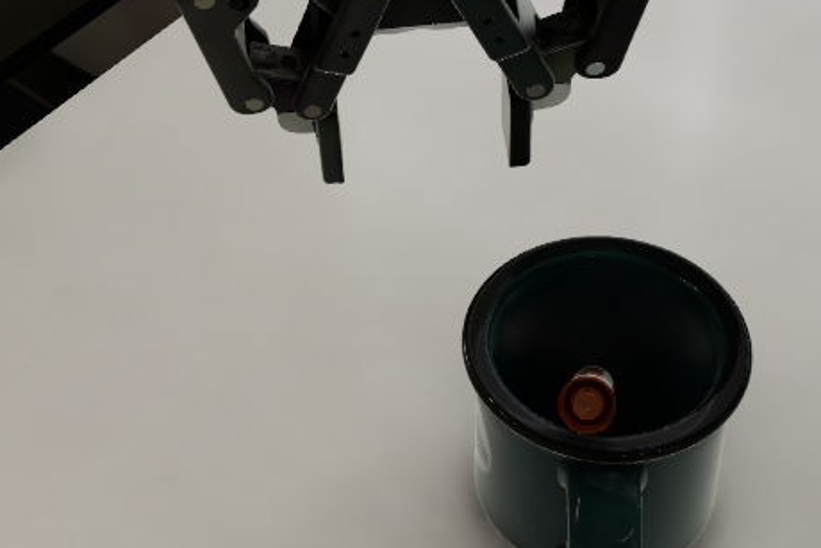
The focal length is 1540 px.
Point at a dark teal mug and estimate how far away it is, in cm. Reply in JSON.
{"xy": [547, 315], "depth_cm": 62.1}
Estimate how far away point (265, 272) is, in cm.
74.0
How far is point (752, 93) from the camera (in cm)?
77.5
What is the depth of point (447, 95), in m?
0.805
